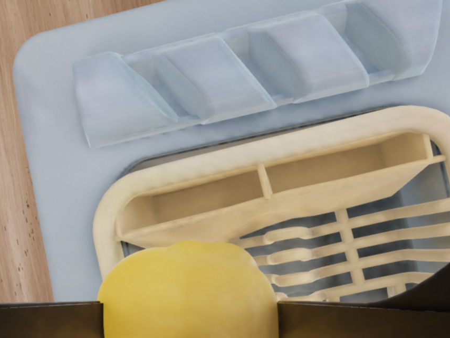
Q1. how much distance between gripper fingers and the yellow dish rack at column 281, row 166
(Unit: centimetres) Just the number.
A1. 9.5

